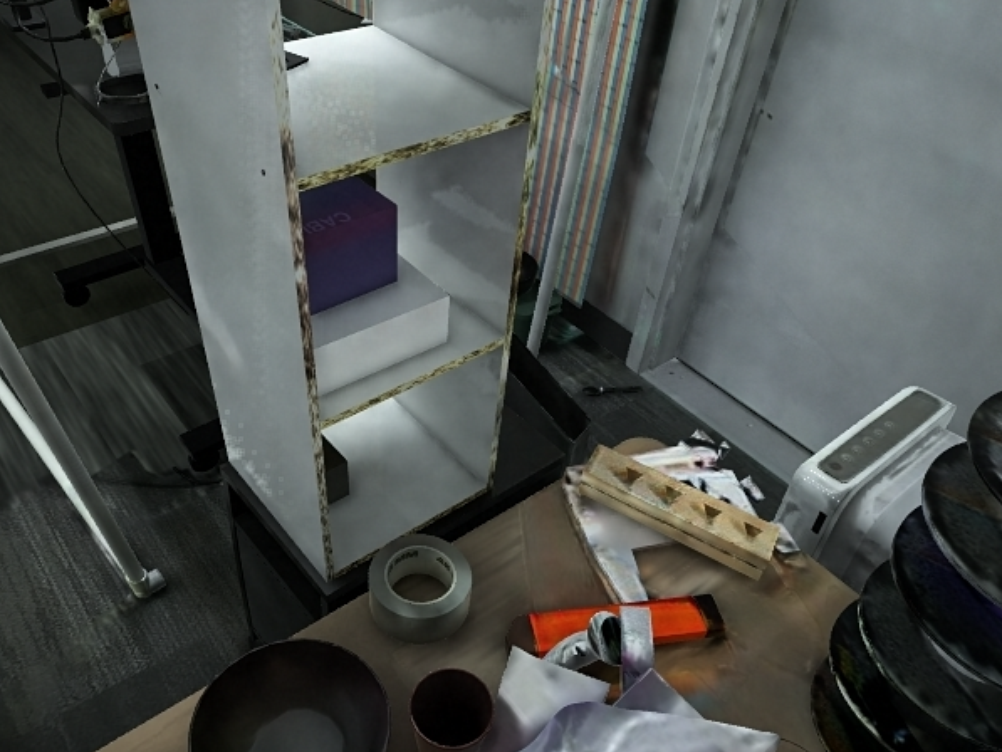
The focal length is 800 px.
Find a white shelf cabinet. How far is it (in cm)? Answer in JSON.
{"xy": [260, 120], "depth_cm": 69.6}
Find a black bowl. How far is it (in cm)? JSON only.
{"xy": [329, 742], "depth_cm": 74.7}
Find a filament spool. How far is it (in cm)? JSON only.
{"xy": [932, 673], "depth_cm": 67.4}
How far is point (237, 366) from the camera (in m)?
1.050
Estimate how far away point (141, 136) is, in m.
2.089
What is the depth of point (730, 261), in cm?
203.2
